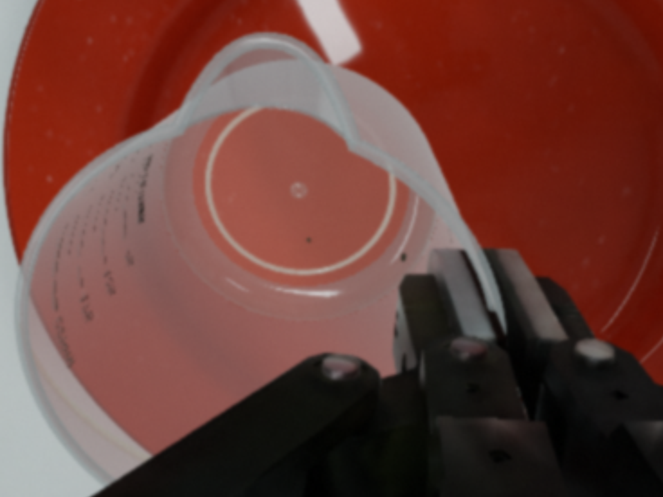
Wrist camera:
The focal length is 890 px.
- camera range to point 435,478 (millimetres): 103
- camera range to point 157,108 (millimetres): 288
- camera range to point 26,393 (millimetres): 354
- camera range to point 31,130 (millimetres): 273
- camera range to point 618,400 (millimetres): 118
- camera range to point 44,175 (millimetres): 281
